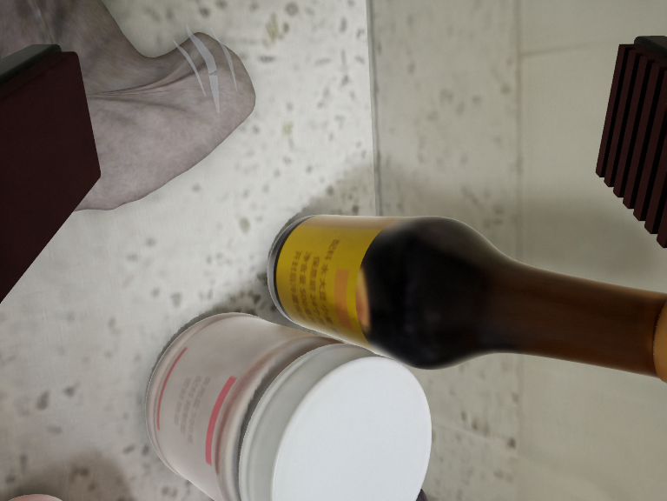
camera to the dark sauce bottle at (388,306) distance pls
I need it in meters.
0.298 meters.

Which has the lower depth value, the spot at pixel (62,194) or the spot at pixel (650,362)?
The spot at pixel (62,194).

What's the distance to the spot at pixel (297,338) from the camera position in meters?
0.304 meters.

Depth estimate for the spot at pixel (11,0), please. I need it in meters.
0.266 meters.

The spot at pixel (398,352) or the spot at pixel (16,78), farther from camera?
The spot at pixel (398,352).

What depth would a depth sensor at the camera report for the spot at pixel (452,265) in meters?
0.290 meters.

